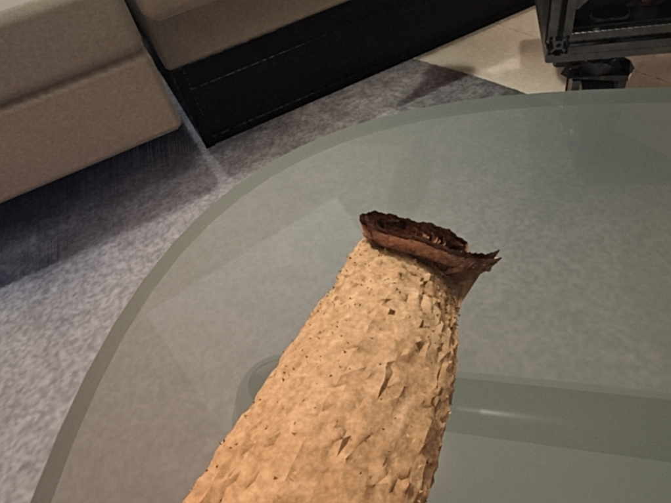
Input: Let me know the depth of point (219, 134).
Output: 1176 millimetres
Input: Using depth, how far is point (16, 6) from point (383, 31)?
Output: 793 millimetres
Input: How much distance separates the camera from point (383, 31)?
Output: 1222 millimetres
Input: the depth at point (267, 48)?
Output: 1114 millimetres
